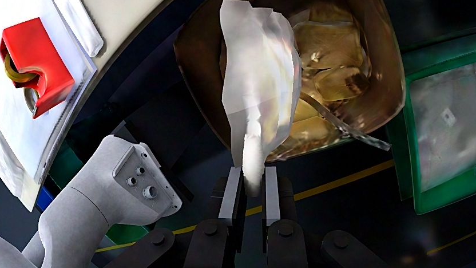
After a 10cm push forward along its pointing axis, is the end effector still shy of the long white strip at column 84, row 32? yes
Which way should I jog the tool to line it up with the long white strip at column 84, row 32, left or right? left
